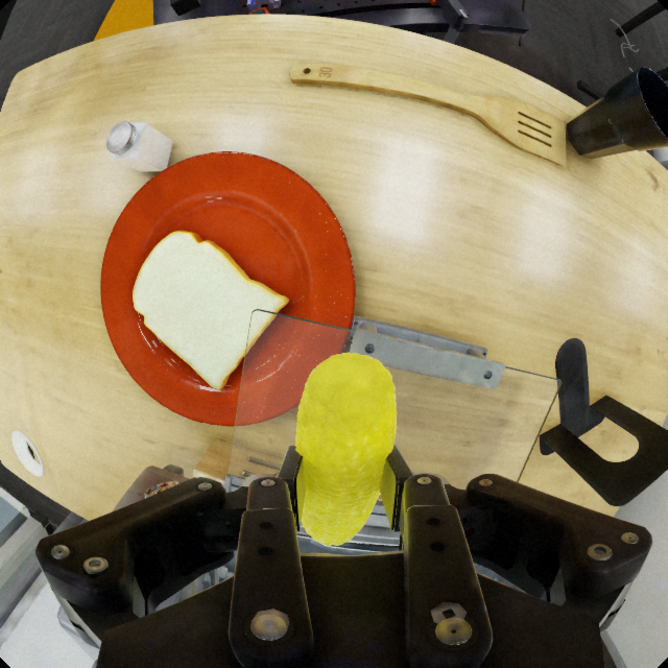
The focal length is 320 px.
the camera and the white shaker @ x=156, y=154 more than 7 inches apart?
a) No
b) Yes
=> b
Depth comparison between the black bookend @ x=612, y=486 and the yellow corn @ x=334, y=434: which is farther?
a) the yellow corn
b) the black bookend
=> b
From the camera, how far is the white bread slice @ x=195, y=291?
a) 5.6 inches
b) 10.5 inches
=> b
